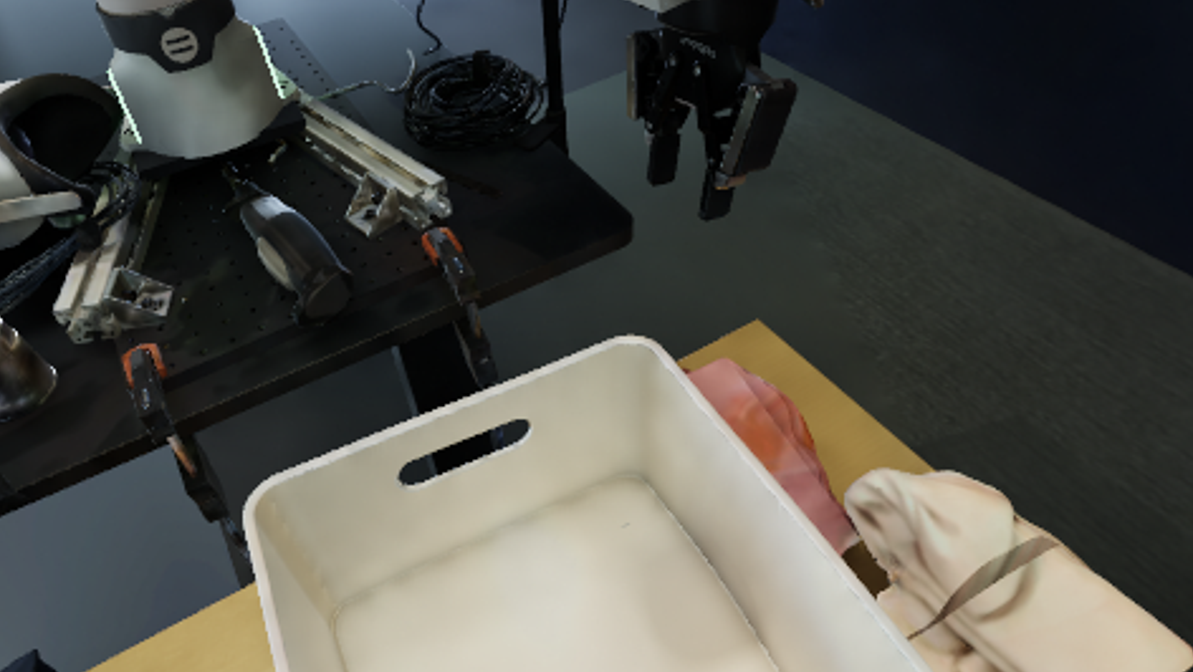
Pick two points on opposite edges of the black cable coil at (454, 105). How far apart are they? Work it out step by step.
Physical size: about 15.4 cm
Edge pixels: (402, 123), (535, 79)
Size in pixels = sqrt((535 - 402)^2 + (123 - 79)^2) = 140 px
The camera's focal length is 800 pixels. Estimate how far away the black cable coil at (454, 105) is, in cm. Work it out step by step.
Depth = focal length * physical size / size in pixels = 800 * 15.4 / 140 = 88.0 cm
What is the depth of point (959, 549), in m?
0.480
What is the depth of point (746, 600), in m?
0.551
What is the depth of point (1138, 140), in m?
1.763
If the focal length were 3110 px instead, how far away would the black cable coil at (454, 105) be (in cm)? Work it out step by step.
Depth = focal length * physical size / size in pixels = 3110 * 15.4 / 140 = 342.1 cm
